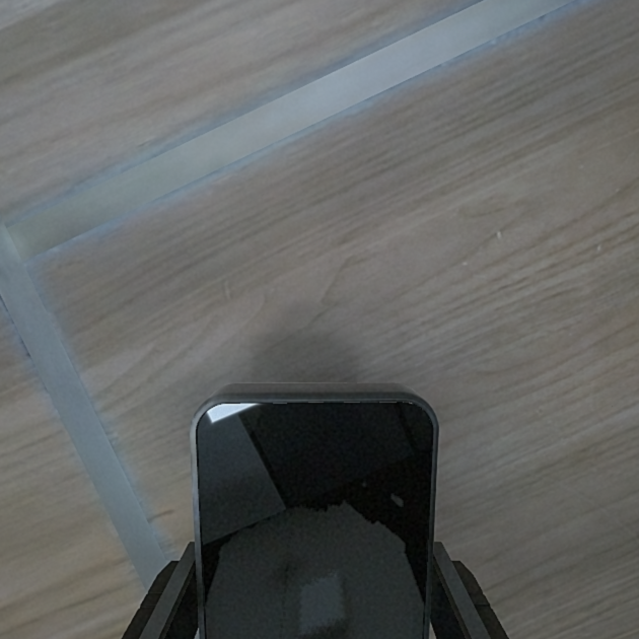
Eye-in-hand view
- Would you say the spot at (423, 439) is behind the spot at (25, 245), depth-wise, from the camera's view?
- No
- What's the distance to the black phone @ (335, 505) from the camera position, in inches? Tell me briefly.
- Looks like 3.5 inches.
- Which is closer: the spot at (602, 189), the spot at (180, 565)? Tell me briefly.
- The spot at (180, 565), it seems.
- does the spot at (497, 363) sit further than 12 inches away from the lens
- No
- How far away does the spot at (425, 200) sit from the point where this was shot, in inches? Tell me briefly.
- It's 5.6 inches away.
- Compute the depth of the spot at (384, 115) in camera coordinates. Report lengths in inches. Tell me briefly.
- It's about 5.5 inches away.
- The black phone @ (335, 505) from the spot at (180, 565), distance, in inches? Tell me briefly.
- Just about 2.2 inches.
